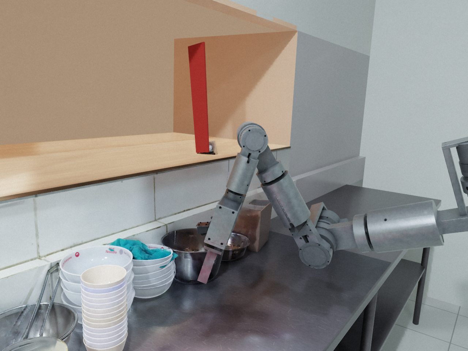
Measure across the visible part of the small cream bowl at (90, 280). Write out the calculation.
True size ≈ 9.1 cm
Edge pixels: (80, 279), (126, 274)
Size in pixels = √((126 − 80)² + (279 − 274)²) = 46 px
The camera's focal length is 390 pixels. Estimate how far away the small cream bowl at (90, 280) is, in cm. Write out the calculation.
Distance from the camera = focal length × true size / size in pixels = 390 × 9.1 / 46 = 77.2 cm
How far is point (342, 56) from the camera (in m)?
2.451
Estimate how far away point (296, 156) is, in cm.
212.6
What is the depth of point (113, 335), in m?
0.812
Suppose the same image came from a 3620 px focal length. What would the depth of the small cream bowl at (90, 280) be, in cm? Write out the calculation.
Distance from the camera = focal length × true size / size in pixels = 3620 × 9.1 / 46 = 716.1 cm
